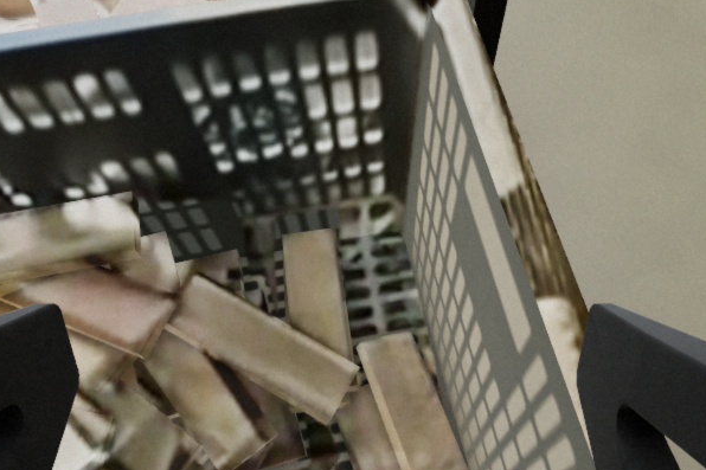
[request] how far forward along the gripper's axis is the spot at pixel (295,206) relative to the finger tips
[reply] 41.2 cm.
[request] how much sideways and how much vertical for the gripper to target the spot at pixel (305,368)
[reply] 4.1 cm left and 25.3 cm down.
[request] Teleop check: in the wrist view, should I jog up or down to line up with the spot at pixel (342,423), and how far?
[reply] 31.3 cm down.
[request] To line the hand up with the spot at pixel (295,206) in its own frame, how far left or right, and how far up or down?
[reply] 5.5 cm left and 17.1 cm down.
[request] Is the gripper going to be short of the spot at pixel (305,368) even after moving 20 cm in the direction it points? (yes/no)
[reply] Yes.
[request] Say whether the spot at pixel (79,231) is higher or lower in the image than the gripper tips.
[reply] Higher.
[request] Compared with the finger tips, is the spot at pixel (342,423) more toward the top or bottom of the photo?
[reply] Bottom.
